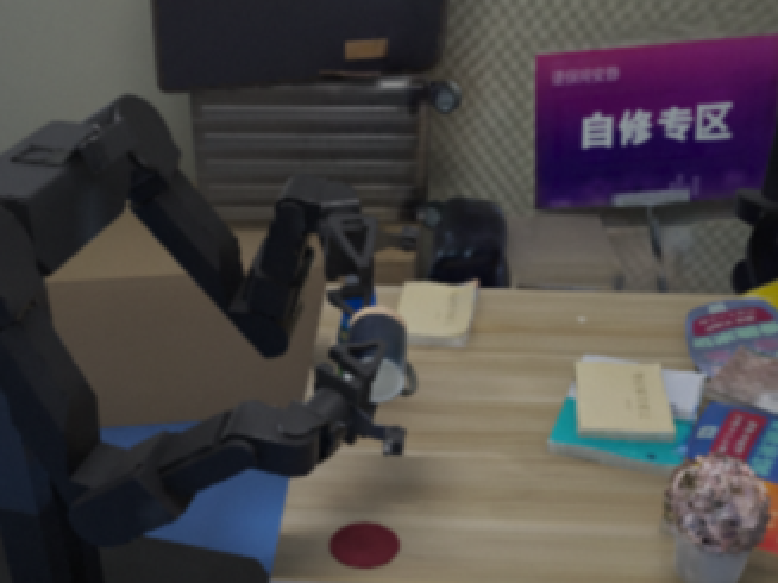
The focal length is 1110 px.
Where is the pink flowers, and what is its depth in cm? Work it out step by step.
Position in the image: (731, 517)
Opposite edges: (668, 530), (768, 511)
Size in pixels = sqrt((768 - 668)^2 + (530 - 511)^2) = 102 px
True size ≈ 11.8 cm
Distance = focal length * true size / size in pixels = 1110 * 11.8 / 102 = 128.4 cm
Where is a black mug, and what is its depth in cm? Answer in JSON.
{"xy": [386, 386], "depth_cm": 145.3}
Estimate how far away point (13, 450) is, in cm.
166.8
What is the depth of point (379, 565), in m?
1.431
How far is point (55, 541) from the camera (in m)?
1.795
